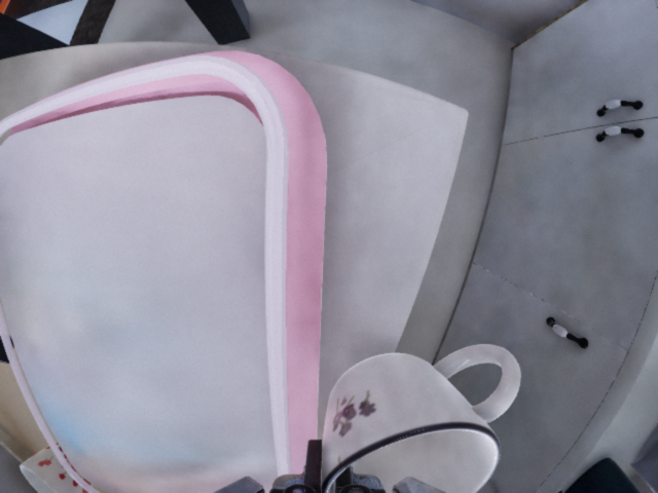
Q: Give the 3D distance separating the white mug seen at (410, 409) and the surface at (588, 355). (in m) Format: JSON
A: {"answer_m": 0.545}
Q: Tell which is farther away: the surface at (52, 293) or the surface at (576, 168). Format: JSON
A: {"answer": "surface at (576, 168)"}
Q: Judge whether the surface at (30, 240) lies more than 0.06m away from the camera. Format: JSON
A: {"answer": true}
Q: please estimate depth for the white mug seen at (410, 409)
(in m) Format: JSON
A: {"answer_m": 0.099}
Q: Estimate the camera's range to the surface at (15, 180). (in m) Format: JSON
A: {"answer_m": 0.107}
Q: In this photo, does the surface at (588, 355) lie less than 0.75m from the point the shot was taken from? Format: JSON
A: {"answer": true}
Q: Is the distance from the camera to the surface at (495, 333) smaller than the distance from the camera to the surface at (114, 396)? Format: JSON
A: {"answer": false}
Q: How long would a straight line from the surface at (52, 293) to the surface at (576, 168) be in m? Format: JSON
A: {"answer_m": 0.848}
